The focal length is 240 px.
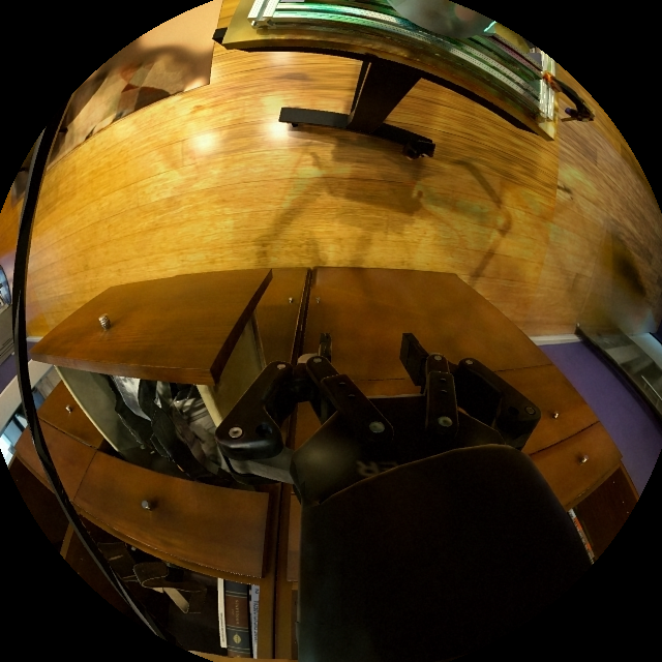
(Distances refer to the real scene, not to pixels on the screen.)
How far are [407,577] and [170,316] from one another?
270 millimetres

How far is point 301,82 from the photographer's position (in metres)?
0.613

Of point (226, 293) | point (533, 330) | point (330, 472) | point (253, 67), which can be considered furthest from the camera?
point (533, 330)

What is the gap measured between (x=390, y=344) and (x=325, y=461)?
52.0cm

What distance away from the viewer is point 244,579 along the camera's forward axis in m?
0.167

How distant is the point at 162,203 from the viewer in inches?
33.51

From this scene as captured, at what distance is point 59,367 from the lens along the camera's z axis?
0.187 metres

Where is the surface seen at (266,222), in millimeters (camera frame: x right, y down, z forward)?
(-282, -471, 957)

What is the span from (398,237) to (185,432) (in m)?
1.055

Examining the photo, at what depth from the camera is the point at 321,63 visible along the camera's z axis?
56.0 cm

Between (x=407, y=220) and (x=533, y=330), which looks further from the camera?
(x=533, y=330)

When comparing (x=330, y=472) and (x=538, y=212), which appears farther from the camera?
(x=538, y=212)

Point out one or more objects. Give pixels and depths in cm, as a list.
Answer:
- closed drawer (122, 487): 21.9 cm

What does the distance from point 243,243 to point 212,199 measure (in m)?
0.262

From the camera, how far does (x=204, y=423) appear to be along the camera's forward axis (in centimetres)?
27.0

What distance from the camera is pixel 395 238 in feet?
3.309

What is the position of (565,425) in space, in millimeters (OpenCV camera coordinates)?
(495, 200, 310)

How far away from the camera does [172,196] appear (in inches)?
33.08
